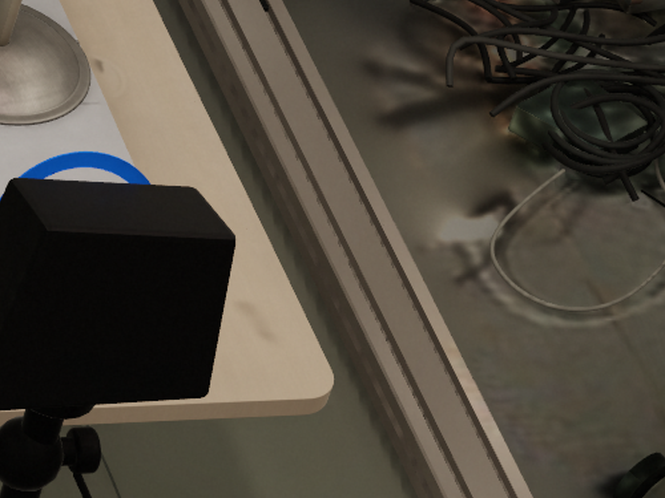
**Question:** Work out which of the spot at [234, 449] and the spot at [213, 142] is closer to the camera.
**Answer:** The spot at [213, 142], it seems.

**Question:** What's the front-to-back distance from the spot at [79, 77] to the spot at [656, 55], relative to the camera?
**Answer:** Roughly 1.36 m farther from the camera.

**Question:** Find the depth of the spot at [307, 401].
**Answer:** The camera is 3.53 m from the spot at [307, 401].

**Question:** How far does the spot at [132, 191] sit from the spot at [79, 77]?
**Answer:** ~1.08 m

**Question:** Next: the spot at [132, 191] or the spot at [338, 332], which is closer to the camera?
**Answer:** The spot at [132, 191] is the nearer one.

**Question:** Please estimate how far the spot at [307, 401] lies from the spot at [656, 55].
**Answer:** Looks like 1.60 m.

